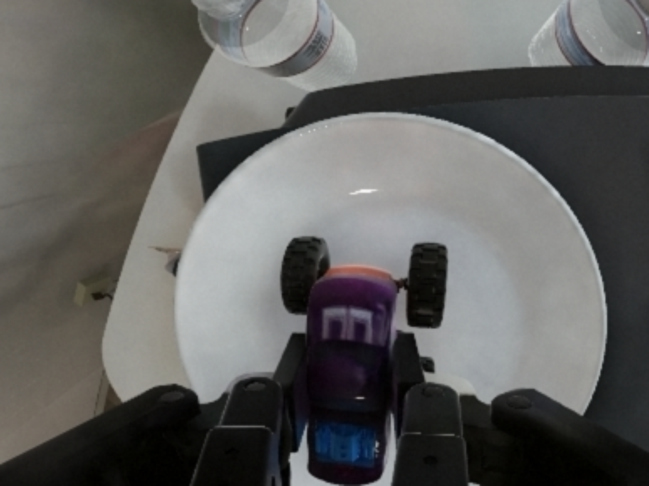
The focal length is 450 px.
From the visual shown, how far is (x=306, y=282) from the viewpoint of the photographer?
0.451 ft

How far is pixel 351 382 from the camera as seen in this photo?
119 mm

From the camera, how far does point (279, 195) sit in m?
0.167

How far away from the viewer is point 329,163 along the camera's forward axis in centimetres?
15.9

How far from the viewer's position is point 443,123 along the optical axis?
0.139 meters

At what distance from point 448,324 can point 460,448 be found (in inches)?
4.34

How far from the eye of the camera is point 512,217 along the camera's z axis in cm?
15.1

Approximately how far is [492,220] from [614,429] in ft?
0.388

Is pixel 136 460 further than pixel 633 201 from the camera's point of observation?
No

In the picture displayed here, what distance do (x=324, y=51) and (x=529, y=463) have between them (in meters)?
0.253

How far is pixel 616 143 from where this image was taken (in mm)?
143

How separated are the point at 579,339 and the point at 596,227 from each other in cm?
4.4

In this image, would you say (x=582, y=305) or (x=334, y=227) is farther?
(x=334, y=227)

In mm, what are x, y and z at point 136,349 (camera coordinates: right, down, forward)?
(-218, 118, 479)

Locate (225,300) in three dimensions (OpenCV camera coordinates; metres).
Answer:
(-0.041, 0.023, 0.183)

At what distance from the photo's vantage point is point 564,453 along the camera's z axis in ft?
0.222

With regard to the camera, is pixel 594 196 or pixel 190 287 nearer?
pixel 594 196
